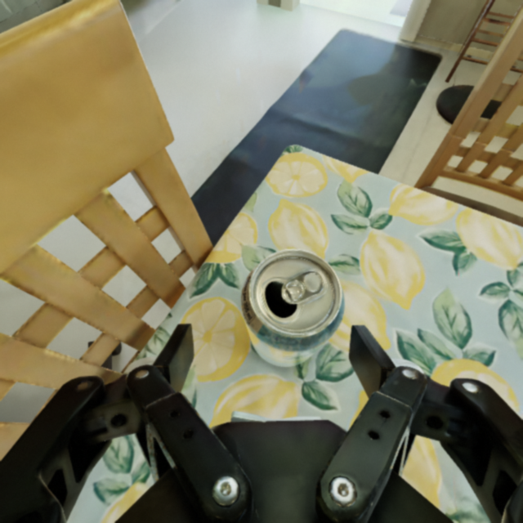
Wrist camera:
1. Edge to edge, how wide is the drink can at (297, 309)?
Approximately 73mm
2. Compare the drink can at (297, 309) with the chair at (480, 96): which one is closer to the camera?
The drink can
3. how far is the drink can at (297, 309) from the chair at (480, 96) in real life
Approximately 643mm
